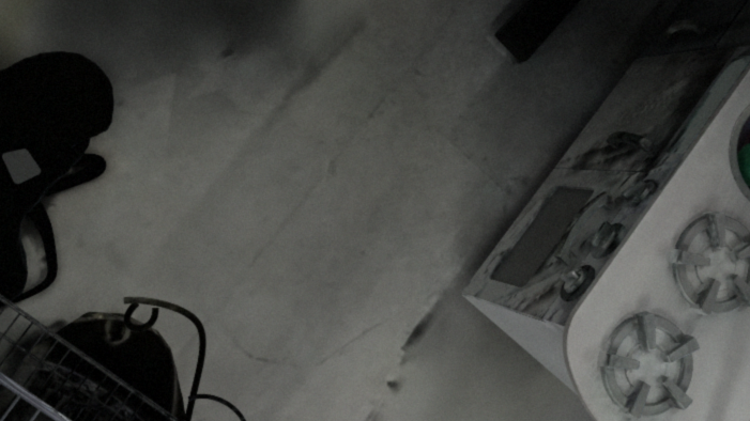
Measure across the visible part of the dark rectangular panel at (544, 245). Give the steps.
Physical span ~ 26.1 cm
Endpoints: (502, 307), (597, 171)
Span in pixels = sqrt((597 - 502)**2 + (307 - 171)**2) = 166 px
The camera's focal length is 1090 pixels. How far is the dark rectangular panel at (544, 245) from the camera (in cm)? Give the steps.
Distance = focal length * physical span / span in pixels = 1090 * 26.1 / 166 = 171.4 cm
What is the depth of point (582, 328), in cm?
141.3
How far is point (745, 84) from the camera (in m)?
1.501
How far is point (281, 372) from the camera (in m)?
1.754
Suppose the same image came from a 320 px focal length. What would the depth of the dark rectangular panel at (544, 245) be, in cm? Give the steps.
Distance = focal length * physical span / span in pixels = 320 * 26.1 / 166 = 50.3 cm
